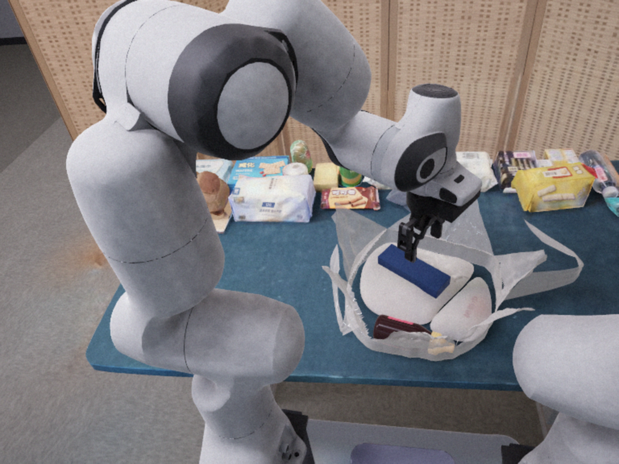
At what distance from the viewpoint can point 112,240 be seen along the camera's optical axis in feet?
1.32

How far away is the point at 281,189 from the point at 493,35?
104.2 centimetres

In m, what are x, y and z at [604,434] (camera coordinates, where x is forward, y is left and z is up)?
(0.533, -0.341, -0.235)

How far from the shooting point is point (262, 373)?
1.736ft

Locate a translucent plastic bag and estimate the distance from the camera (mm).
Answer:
(352,225), 1042 mm

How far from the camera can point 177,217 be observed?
1.343ft

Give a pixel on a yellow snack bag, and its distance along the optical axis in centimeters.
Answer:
[561, 188], 112.7 centimeters

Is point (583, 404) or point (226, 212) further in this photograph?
point (226, 212)

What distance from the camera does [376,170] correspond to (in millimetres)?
692

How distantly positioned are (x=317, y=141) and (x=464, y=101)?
690 millimetres

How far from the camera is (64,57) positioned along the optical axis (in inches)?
63.41

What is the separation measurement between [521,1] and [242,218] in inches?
47.70

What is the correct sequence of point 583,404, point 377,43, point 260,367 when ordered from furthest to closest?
1. point 377,43
2. point 260,367
3. point 583,404

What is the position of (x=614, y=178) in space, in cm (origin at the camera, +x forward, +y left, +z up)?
(116.2, -77.0, 13.5)

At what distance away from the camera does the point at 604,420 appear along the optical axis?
430 mm

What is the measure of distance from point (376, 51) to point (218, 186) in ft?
3.39

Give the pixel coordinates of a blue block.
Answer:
(393, 258)

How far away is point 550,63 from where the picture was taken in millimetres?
1613

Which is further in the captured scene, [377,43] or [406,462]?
[377,43]

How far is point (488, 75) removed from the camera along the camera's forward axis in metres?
1.76
